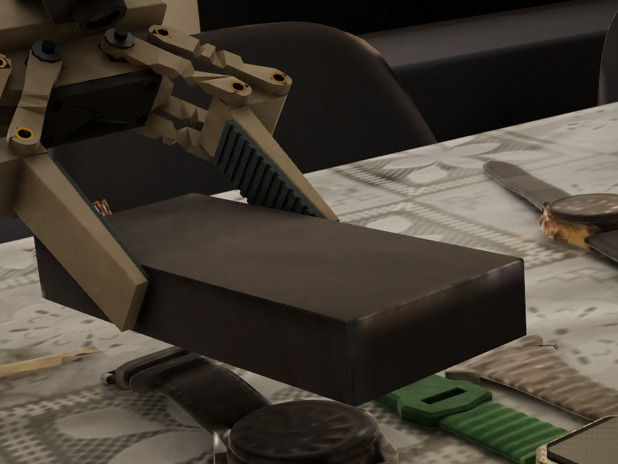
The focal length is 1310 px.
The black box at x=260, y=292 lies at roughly 345 millimeters from the camera.
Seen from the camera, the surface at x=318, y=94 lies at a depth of 1017 millimeters.
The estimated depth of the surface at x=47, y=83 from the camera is 417 millimeters.
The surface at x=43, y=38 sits 437 millimeters from the camera.
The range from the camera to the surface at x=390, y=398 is 435 millimeters.
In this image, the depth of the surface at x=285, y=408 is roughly 411 millimeters.
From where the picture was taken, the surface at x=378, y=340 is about 323 millimeters away.
